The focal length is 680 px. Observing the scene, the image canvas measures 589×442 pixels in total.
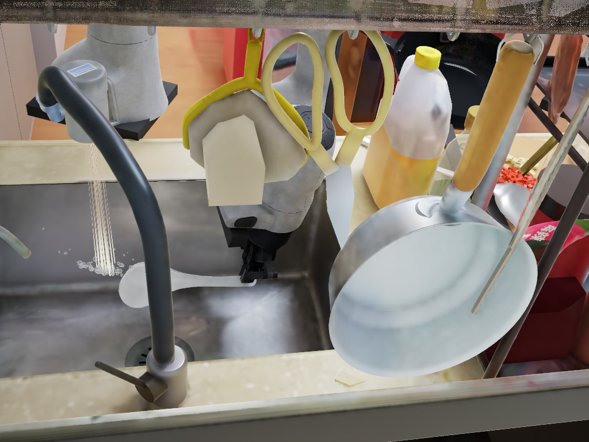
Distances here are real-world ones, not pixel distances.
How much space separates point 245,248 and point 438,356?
43.9cm

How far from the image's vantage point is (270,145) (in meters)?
0.50

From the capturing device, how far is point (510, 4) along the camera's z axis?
1.436ft

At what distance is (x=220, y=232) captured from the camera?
1.16 metres

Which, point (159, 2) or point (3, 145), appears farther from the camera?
point (3, 145)

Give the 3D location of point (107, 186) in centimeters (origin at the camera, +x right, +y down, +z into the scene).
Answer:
(-29.0, -5.4, 105.5)

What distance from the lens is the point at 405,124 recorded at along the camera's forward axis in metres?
0.96

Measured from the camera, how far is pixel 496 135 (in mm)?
531

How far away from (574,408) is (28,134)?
2010mm

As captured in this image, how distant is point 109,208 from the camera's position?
1085 millimetres

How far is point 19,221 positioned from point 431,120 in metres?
0.65

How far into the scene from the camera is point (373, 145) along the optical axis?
3.521 ft

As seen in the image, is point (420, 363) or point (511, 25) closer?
point (511, 25)

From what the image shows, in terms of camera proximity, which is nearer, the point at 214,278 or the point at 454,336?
the point at 454,336

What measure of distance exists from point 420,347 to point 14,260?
0.72 metres

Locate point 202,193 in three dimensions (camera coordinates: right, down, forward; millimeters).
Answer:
(-148, -45, 1099)

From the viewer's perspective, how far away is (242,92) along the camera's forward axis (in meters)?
0.46
